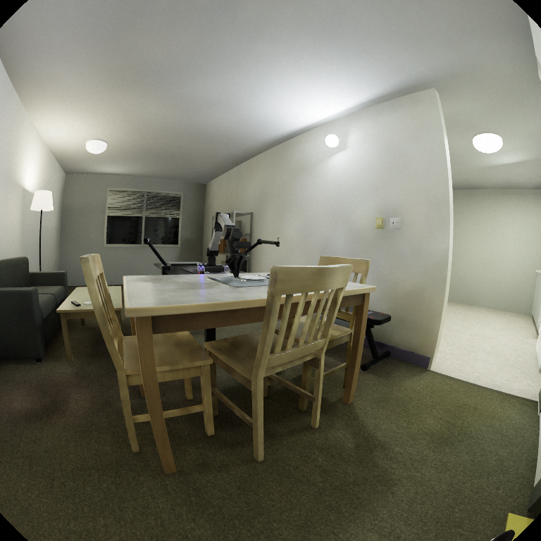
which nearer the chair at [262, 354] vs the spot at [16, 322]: the chair at [262, 354]
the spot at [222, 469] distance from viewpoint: 2.7 feet
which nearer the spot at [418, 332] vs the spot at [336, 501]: the spot at [336, 501]
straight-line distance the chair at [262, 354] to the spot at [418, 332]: 5.4 feet
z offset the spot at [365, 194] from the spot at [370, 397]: 2.8 feet
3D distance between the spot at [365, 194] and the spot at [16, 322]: 10.8 feet
